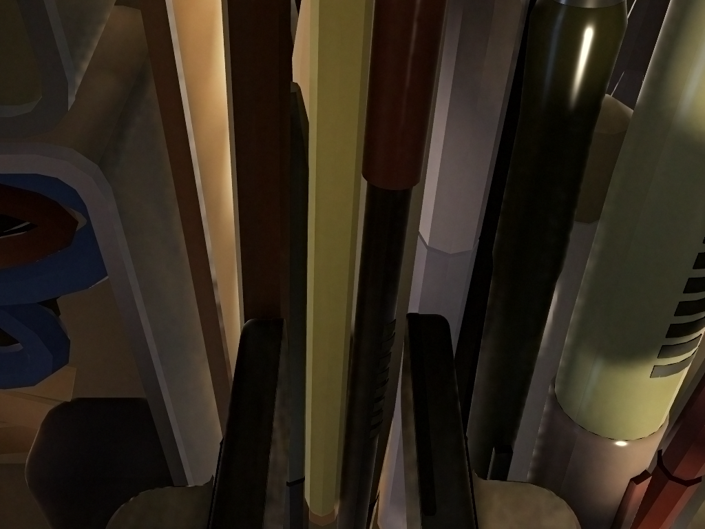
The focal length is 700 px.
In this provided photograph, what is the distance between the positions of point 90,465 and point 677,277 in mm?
147

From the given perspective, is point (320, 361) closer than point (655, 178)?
No

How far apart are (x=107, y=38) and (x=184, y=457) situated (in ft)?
0.250

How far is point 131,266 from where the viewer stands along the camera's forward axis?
0.100m

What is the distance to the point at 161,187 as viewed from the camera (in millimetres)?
122

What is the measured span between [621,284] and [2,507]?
197 mm

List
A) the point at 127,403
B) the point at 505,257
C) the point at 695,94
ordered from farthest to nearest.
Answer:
the point at 127,403 > the point at 505,257 > the point at 695,94

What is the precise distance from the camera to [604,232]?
3.84 inches

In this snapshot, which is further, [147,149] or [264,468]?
[147,149]

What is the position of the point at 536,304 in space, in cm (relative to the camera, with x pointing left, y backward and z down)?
(-2.8, -10.7, 0.6)

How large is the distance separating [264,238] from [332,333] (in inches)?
1.05

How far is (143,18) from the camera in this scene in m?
0.074

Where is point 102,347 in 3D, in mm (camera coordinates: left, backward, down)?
(66, -186, 22)

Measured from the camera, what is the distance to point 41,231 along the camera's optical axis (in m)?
0.117

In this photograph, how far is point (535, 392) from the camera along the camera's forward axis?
13.1 centimetres

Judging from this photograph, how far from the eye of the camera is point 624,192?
9.1 centimetres

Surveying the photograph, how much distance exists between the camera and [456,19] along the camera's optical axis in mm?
84
